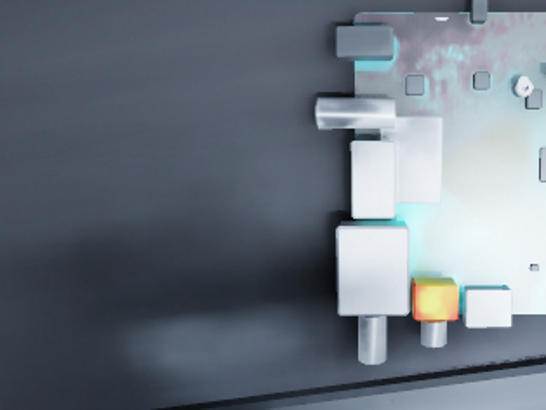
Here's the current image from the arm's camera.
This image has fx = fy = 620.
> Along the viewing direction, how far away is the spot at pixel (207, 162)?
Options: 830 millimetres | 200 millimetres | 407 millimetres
200 millimetres
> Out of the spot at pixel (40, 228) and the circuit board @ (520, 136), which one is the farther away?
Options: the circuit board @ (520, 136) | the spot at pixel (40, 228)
the spot at pixel (40, 228)
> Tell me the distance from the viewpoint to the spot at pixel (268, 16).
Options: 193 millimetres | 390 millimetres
193 millimetres
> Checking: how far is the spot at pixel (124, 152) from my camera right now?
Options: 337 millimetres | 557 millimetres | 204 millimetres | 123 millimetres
204 millimetres
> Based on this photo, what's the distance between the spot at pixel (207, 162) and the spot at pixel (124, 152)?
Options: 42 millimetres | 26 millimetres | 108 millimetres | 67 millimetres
26 millimetres
